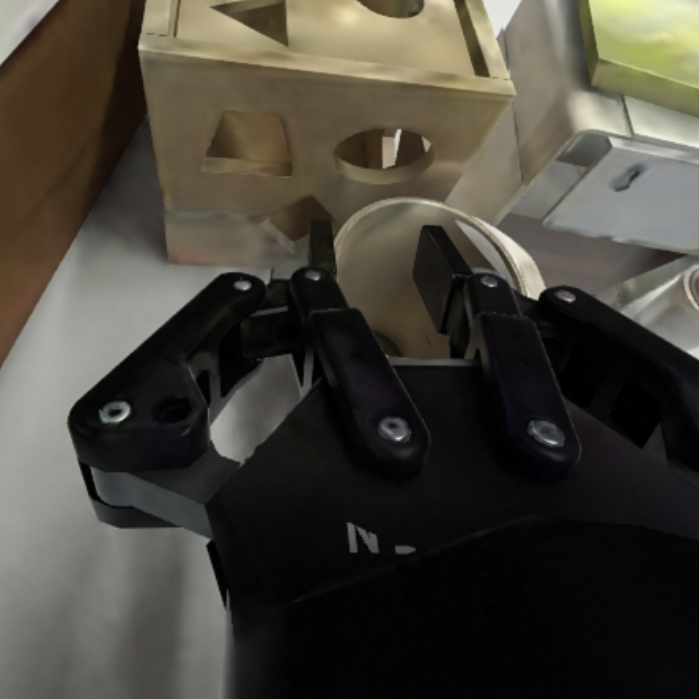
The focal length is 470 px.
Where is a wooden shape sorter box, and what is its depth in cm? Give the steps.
Position in the image: (292, 133)
Edge pixels: (138, 54), (505, 111)
Size in the image = √((505 − 138)² + (111 − 54)²) = 371 px
True size ≈ 13.9 cm
Depth = focal length × true size ÷ size in the image = 470 × 13.9 ÷ 371 = 17.6 cm
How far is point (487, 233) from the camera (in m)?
0.200
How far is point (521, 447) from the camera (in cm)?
7.7
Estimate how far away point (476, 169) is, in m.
0.264
